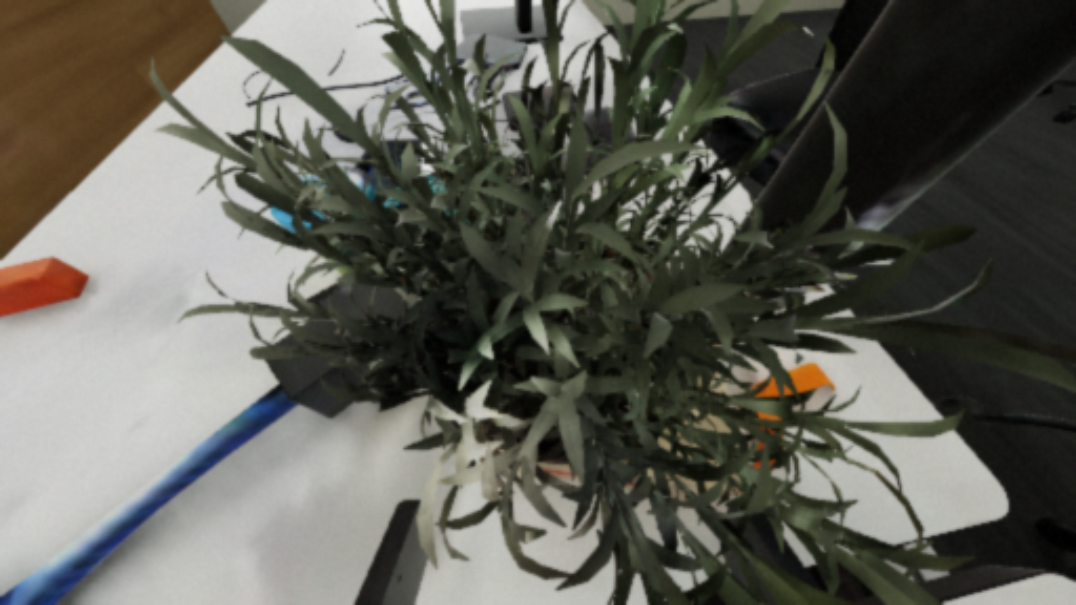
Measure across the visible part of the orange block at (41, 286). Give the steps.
Actual span: about 3.7 cm
Endpoints: (35, 260), (46, 304)
Span in pixels = sqrt((46 - 35)^2 + (304 - 260)^2) = 45 px
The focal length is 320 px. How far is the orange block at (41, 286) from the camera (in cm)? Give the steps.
Distance from the camera = focal length * actual span / span in pixels = 320 * 3.7 / 45 = 26.3 cm
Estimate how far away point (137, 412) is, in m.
0.226
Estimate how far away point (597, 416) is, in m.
0.063
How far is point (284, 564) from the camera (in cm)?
17.9
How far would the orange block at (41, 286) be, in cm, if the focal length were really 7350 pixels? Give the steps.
Distance from the camera = focal length * actual span / span in pixels = 7350 * 3.7 / 45 = 604.3 cm
